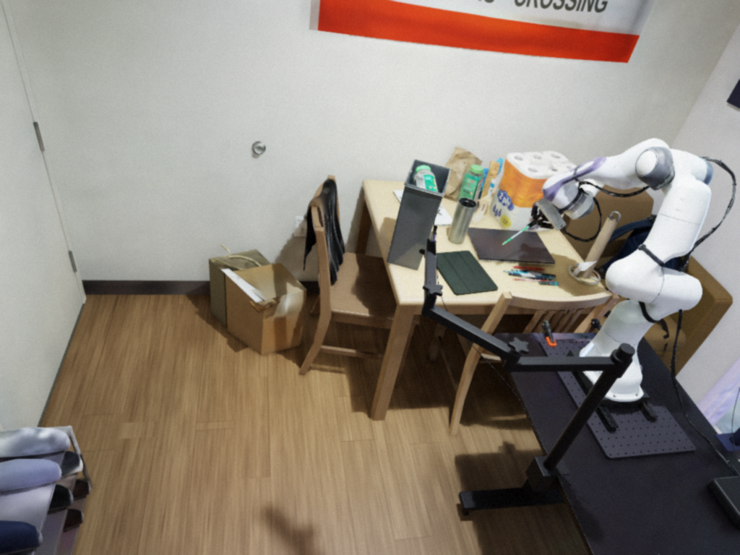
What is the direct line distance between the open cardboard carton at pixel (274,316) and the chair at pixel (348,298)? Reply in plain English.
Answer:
I get 38 cm.
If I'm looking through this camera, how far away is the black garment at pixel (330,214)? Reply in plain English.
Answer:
It's 223 cm away.
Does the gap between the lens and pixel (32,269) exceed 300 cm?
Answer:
No
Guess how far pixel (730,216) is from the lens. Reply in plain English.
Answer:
Maybe 239 cm.
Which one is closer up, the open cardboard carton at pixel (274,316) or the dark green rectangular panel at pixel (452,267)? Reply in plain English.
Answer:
The dark green rectangular panel is the nearer one.
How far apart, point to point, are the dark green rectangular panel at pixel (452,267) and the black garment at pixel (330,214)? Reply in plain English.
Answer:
Around 58 cm.
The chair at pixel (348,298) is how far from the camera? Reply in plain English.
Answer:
The camera is 229 cm from the chair at pixel (348,298).
